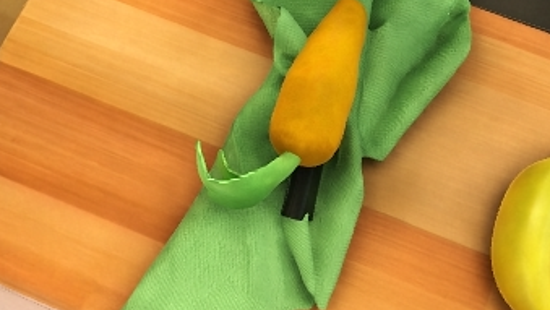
Q1. depth check: point (250, 52) beyond the toy banana at (541, 193)?
A1. yes

Q2. depth check: the green cloth at (422, 41) beyond the toy carrot at (323, 103)?
A2. yes

Q3. depth check: point (182, 112) beyond point (519, 224)?
A3. yes

Q4. depth check: point (26, 28) beyond point (307, 120)?
A4. yes

Q5. does the camera sit more than 74 cm from point (171, 281)
A5. no

Q6. How far from the camera would you say point (302, 44) is? Use cm. A rough figure will do.
A6. approximately 37 cm

